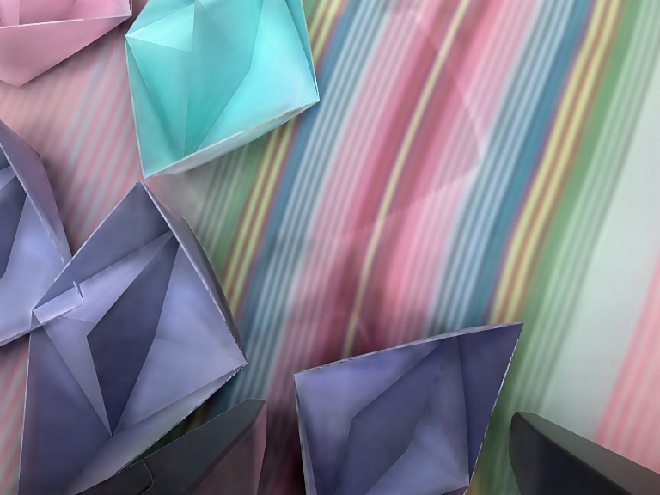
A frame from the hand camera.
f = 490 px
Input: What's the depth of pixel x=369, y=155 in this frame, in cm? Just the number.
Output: 11.9
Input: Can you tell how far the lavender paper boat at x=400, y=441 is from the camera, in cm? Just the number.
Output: 9.4
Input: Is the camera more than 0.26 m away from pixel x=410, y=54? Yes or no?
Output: No.
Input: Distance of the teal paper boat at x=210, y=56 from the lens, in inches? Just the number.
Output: 4.2
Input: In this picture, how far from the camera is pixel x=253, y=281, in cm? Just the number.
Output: 11.6
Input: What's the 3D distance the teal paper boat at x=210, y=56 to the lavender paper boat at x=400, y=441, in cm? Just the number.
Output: 8.9
